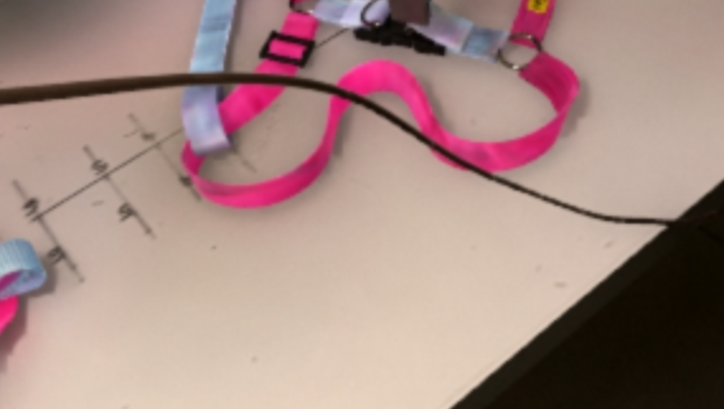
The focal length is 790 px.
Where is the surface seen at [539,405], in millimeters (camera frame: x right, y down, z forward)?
(249, 281, 1073)

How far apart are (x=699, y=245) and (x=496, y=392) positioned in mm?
952

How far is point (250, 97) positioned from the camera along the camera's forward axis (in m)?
0.446

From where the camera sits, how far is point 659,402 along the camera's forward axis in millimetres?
1036

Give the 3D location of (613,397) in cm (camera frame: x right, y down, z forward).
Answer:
(34.9, 26.8, 105.5)

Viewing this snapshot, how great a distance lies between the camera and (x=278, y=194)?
40.2 centimetres

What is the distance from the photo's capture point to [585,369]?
1.090 meters

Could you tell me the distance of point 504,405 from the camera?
3.559ft

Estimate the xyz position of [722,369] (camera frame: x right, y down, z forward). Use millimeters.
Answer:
(502, 230, 1044)

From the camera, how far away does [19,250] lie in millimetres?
390

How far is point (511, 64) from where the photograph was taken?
426mm

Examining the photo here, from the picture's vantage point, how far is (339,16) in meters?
0.482

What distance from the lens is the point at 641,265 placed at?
0.359 metres

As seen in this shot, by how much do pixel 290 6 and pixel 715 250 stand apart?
2.972ft
